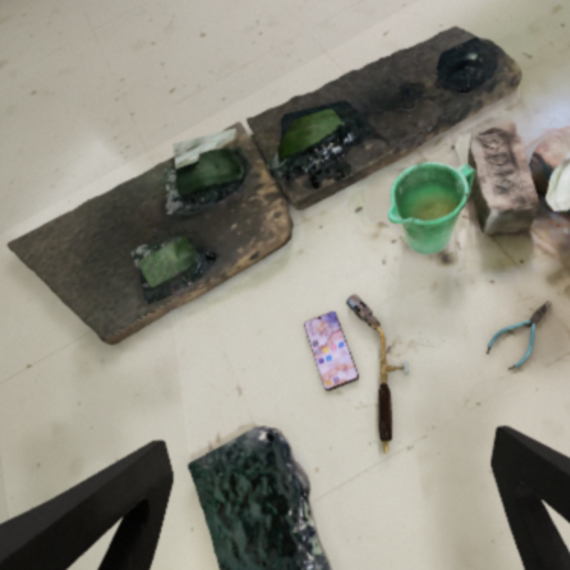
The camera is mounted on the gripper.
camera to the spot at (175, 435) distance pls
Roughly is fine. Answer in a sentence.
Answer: From the lens, the spot at (175, 435) is about 3 feet away.
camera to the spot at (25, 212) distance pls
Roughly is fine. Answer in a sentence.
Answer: From the lens, the spot at (25, 212) is about 4 feet away.
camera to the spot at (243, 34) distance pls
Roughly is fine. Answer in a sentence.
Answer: From the lens, the spot at (243, 34) is about 5 feet away.
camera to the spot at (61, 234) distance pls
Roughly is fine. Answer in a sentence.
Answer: From the lens, the spot at (61, 234) is about 4 feet away.
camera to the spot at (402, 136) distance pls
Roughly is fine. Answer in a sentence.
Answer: From the lens, the spot at (402, 136) is about 3 feet away.
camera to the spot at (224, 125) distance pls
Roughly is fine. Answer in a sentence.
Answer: From the lens, the spot at (224, 125) is about 4 feet away.
